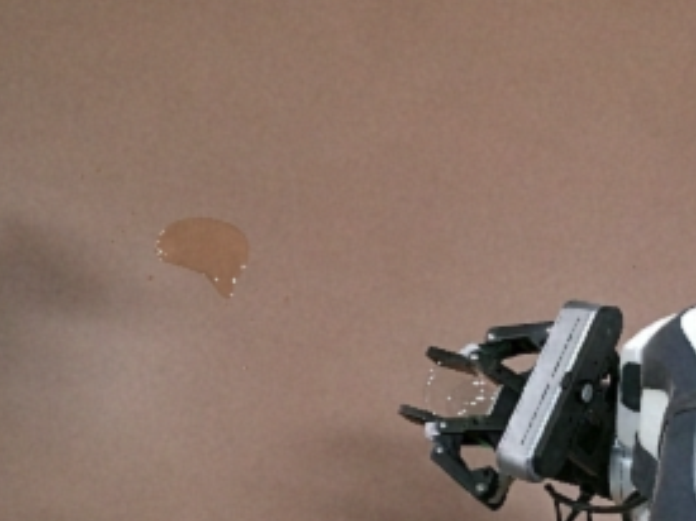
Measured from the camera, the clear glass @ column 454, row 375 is 85.7 centimeters away.
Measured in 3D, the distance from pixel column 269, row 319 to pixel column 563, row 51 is 39.1 centimeters.
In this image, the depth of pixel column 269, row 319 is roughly 112.0 centimeters.
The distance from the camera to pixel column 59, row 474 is 109.6 centimeters.
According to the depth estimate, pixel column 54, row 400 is 112.1 centimeters from the camera.
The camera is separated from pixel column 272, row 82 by 120.5 centimeters.
